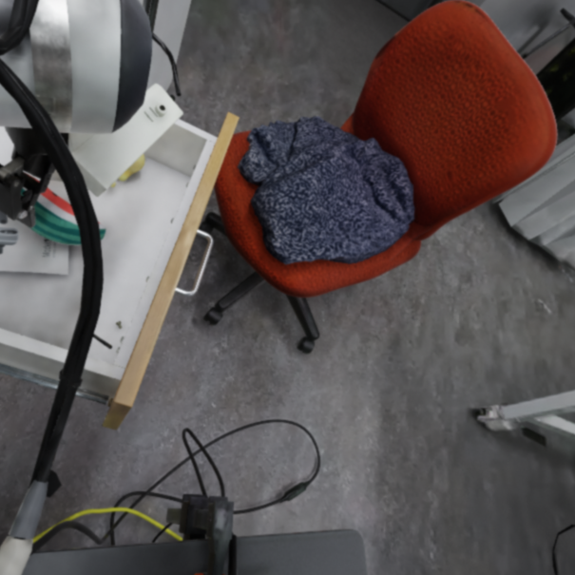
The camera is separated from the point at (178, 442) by 1.195m.
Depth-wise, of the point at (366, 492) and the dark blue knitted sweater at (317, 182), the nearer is the dark blue knitted sweater at (317, 182).
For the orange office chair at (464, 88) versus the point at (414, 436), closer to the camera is the orange office chair at (464, 88).
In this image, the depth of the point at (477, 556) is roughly 1.470m.
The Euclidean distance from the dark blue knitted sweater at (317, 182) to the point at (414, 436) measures 1.062m.
